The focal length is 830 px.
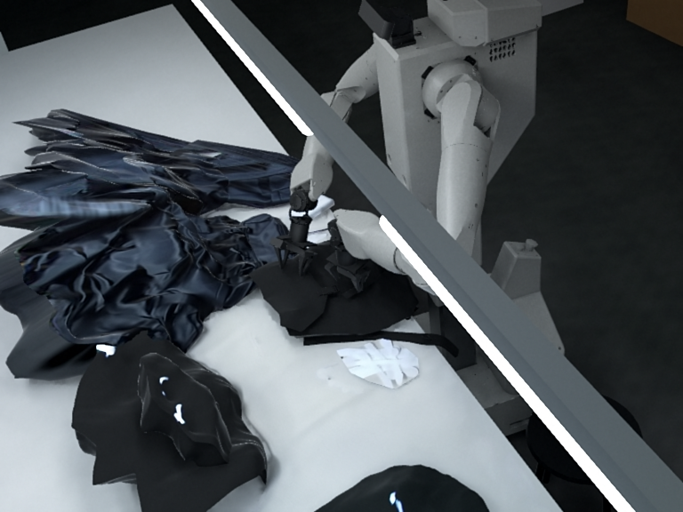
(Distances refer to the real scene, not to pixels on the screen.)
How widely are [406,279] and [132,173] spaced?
94.4 cm

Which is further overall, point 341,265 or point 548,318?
point 548,318

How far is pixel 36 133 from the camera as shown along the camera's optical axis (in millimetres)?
3248

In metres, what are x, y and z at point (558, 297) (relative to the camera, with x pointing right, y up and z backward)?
(0.898, -0.171, -3.432)

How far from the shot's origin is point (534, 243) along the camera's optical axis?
2.692 meters

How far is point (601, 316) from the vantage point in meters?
3.318

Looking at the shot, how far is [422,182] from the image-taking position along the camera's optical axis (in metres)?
2.294

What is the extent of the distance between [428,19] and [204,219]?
1.034 meters

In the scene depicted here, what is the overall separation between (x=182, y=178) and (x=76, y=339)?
2.848ft

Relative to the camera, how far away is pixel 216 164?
9.892ft

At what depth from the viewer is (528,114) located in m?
2.265

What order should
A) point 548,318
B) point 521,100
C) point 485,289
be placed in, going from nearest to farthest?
point 485,289 < point 521,100 < point 548,318

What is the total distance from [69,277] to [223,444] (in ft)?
2.491

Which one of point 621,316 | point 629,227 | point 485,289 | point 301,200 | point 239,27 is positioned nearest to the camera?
point 485,289

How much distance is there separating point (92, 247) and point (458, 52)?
1.210m

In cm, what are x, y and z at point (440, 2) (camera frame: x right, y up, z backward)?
(24.9, 63.8, -208.6)

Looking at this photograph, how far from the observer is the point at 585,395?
0.671 metres

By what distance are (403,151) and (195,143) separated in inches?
48.23

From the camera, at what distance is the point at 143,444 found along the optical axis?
2013mm

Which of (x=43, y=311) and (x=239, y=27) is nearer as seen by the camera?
(x=239, y=27)

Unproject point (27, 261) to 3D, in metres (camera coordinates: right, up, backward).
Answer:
(-0.909, -0.017, -2.401)

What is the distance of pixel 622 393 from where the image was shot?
3.017 m

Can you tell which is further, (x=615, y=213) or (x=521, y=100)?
(x=615, y=213)
